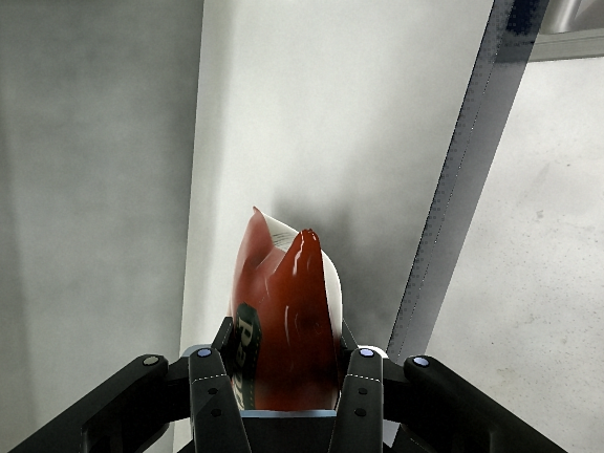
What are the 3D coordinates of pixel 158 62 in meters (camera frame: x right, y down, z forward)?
(-0.171, -0.195, 0.338)

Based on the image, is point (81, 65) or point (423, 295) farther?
point (81, 65)

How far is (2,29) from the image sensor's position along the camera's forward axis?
24.8 cm

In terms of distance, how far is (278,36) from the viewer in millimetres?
252

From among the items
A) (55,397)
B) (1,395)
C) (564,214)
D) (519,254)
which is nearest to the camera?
(1,395)

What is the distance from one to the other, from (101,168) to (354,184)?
0.30 meters

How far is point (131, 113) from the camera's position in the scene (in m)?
0.34

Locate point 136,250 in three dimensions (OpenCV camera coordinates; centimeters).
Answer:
(-22.7, 3.2, 38.8)

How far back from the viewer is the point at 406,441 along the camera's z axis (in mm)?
785

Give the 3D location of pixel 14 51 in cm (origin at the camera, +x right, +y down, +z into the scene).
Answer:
(-27.0, -16.4, 25.6)

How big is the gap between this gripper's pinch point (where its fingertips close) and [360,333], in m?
0.07

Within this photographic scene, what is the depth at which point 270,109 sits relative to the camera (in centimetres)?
26.7

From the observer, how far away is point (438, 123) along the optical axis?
0.16 meters

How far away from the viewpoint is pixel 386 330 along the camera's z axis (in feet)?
0.63

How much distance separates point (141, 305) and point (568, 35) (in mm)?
918

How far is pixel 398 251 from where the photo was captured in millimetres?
183

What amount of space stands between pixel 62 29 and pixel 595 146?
0.85 meters

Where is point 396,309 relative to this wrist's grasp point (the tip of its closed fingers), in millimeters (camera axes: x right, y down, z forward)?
(68, -7, 23)

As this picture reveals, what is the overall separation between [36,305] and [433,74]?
457 millimetres

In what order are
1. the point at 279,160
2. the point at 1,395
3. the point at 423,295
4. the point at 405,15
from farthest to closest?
the point at 1,395
the point at 279,160
the point at 423,295
the point at 405,15

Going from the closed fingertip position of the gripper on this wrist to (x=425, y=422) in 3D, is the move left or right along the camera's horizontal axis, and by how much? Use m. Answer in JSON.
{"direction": "right", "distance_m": 0.053}

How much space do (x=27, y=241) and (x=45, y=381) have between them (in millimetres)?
197

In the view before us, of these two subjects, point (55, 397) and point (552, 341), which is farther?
point (552, 341)

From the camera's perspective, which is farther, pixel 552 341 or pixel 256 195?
pixel 552 341

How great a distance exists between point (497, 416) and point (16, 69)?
0.42m

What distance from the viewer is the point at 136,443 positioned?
0.315 ft

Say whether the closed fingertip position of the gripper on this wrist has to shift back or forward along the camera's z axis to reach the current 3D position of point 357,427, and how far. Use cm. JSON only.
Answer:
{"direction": "back", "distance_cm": 8.8}
